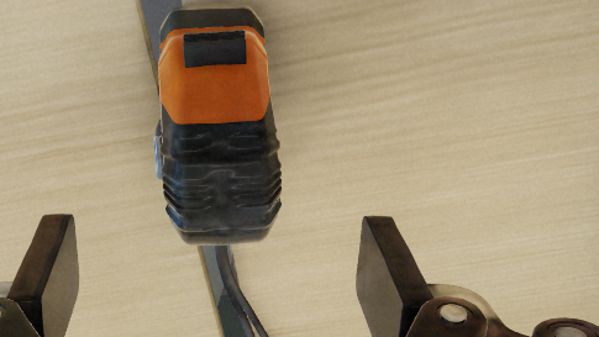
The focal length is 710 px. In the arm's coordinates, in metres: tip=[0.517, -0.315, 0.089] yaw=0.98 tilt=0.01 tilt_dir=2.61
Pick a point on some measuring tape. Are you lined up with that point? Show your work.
Measuring tape: at (226, 85)
Spot straight below the gripper: (214, 186)
Gap right in the image ≈ 0.004 m
Gap up in the image ≈ 0.027 m
Image right, in the arm's axes = (cos(yaw), sin(yaw)) = (cos(0.98), sin(0.98)) = (0.557, 0.830)
Image up, in the arm's axes = (-sin(yaw), cos(yaw)) = (-0.830, 0.557)
Move = gap right × image right + gap up × image up = 0.004 × (0.557, 0.830) + 0.027 × (-0.830, 0.557) = (-0.020, 0.018) m
New position = tip + move = (0.517, -0.315) + (-0.020, 0.018) = (0.497, -0.297) m
Length of the move = √((-0.020)² + 0.018²) = 0.027 m
Lined up (within 0.02 m)? 0.027 ≥ 0.02, so no
